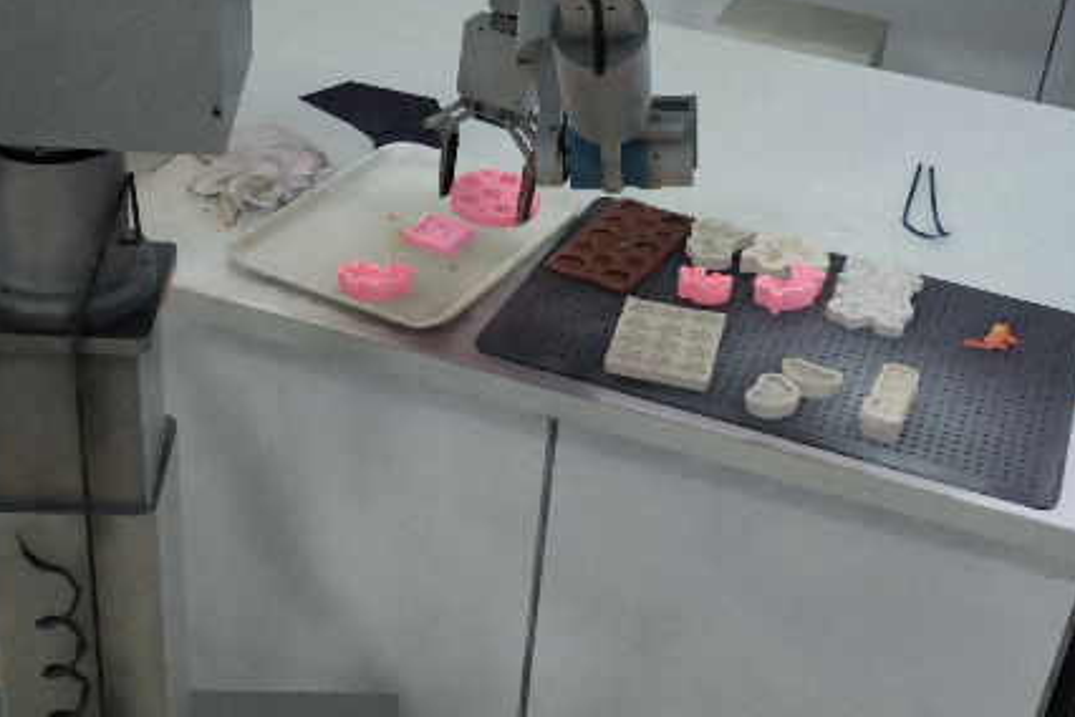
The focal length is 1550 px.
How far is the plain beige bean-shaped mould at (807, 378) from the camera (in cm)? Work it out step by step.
Physical size: about 6.2 cm
Edge pixels: (782, 370), (840, 390)
Size in the image = sqrt((840 - 782)^2 + (390 - 370)^2) = 61 px
Depth = focal length * physical size / size in the image = 1550 * 6.2 / 61 = 157.5 cm
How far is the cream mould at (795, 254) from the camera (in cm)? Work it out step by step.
Physical size: about 10.6 cm
Edge pixels: (741, 254), (830, 254)
Size in the image = 830 - 741 = 89 px
Depth = focal length * physical size / size in the image = 1550 * 10.6 / 89 = 184.6 cm
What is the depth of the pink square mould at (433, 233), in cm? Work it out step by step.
Physical size: about 6.5 cm
Edge pixels: (412, 227), (466, 243)
Size in the image = sqrt((466 - 412)^2 + (243 - 227)^2) = 56 px
Depth = focal length * physical size / size in the image = 1550 * 6.5 / 56 = 179.9 cm
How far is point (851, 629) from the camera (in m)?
1.63
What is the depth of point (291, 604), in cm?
189.3
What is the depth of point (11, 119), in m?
1.03
